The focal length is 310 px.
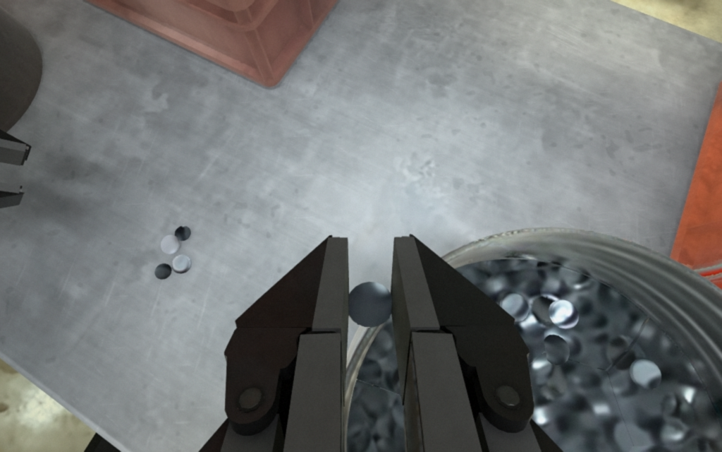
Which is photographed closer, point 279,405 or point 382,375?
point 279,405

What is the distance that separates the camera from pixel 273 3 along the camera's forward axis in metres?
0.29

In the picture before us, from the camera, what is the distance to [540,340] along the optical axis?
0.17 meters

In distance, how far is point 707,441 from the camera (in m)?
0.16

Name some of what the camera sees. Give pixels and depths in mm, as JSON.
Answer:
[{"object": "cylindrical container", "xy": [680, 292], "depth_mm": 156}]

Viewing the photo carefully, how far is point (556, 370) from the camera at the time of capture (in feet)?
0.56

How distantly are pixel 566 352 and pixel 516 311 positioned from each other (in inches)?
1.29

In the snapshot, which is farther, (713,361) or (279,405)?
(713,361)

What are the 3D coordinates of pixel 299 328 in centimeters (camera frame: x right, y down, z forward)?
(-1.3, 2.1, 6.5)

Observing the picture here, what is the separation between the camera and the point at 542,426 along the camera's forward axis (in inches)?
6.47

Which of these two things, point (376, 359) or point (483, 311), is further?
point (376, 359)

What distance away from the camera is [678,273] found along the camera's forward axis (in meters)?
0.15

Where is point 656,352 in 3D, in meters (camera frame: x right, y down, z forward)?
(0.164, 0.070, 0.174)

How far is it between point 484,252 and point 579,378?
8.6 cm

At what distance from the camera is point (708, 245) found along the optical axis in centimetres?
28.9

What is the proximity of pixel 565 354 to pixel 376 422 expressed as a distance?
11.0 cm

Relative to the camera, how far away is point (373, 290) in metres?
0.10

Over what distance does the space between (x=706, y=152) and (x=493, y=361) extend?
443mm
